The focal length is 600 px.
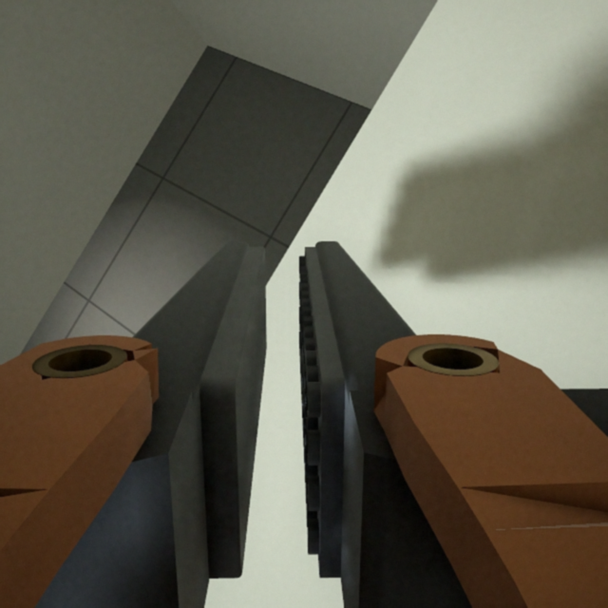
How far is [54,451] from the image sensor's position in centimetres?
2.9

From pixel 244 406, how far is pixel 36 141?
5.179 ft

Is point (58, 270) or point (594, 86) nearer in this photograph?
point (594, 86)

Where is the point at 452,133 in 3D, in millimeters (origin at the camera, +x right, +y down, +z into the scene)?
(38, -43, 151)

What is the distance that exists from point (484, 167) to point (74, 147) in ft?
5.164

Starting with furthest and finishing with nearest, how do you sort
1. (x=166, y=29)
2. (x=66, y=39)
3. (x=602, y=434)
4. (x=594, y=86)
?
(x=166, y=29) > (x=66, y=39) > (x=594, y=86) > (x=602, y=434)

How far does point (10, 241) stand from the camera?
1520mm

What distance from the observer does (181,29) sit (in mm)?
1633

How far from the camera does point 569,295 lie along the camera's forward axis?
0.434 feet

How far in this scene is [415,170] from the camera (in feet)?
0.500

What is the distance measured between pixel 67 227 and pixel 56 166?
184 millimetres

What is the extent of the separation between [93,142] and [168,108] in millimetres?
262

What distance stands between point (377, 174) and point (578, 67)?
2.10 inches

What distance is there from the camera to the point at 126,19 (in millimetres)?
1484

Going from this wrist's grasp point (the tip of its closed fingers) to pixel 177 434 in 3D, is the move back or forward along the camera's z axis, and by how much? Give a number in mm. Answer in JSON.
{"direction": "back", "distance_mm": 71}

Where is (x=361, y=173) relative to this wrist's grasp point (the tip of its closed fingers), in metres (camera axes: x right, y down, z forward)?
(0.019, -0.034, 0.047)

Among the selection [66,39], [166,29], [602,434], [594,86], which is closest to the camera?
[602,434]

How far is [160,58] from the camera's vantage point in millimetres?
1620

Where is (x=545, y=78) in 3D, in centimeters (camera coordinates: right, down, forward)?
(5.9, -5.5, 14.6)

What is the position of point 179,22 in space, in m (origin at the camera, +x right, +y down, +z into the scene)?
(-0.337, -0.759, 1.613)

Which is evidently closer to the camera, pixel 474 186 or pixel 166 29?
pixel 474 186

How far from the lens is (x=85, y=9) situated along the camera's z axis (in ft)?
4.556

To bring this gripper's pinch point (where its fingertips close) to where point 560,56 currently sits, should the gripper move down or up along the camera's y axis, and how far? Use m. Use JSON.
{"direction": "up", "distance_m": 0.060}

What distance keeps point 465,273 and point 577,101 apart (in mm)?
48

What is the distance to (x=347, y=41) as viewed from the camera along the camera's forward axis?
1.218 metres

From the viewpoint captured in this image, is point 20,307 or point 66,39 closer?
point 66,39

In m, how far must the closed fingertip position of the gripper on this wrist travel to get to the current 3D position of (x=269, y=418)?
0.050
